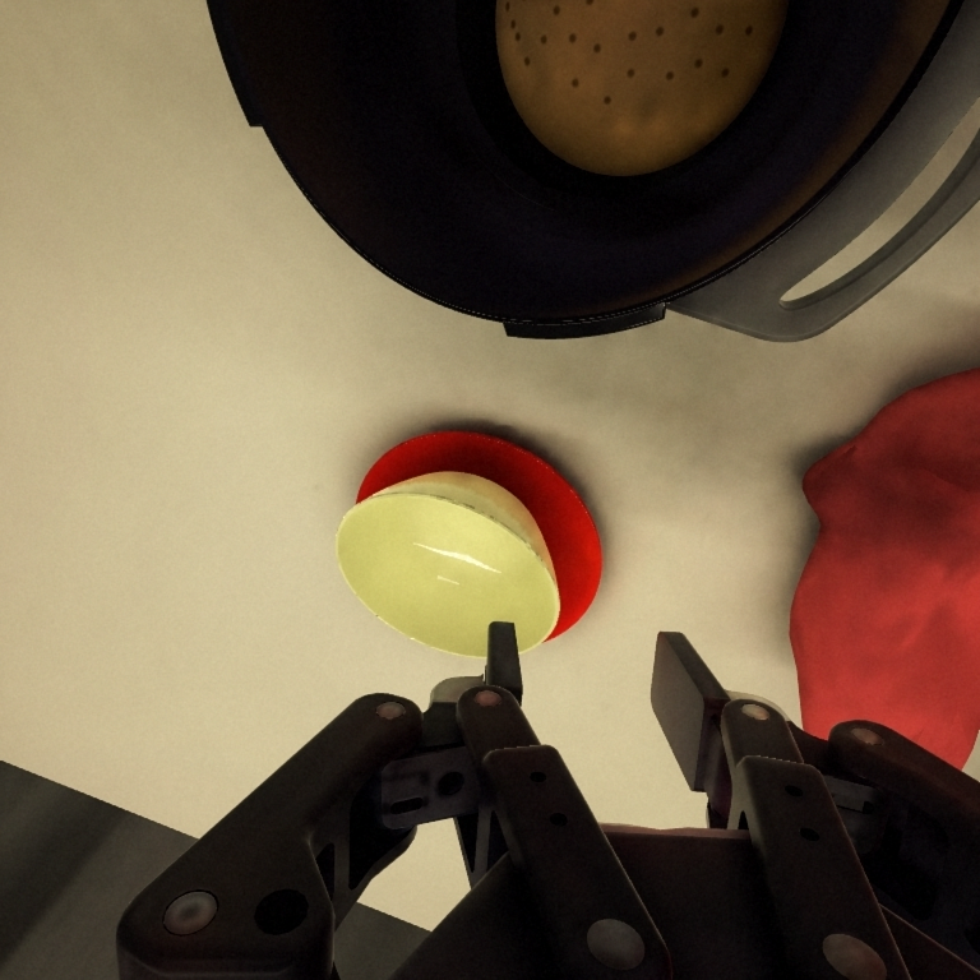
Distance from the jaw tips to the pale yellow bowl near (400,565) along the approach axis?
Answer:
80 millimetres
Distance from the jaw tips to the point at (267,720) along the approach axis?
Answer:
172 millimetres
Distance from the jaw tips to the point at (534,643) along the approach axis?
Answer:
51 millimetres
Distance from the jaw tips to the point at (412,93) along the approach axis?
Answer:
28 millimetres
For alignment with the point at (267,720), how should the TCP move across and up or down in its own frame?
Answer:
153 millimetres left; 125 millimetres down
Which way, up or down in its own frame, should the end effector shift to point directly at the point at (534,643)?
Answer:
down
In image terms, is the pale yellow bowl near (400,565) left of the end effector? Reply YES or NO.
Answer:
YES
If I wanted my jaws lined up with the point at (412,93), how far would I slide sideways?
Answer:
45 millimetres left
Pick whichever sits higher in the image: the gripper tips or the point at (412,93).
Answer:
the point at (412,93)
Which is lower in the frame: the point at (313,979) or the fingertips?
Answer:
the point at (313,979)
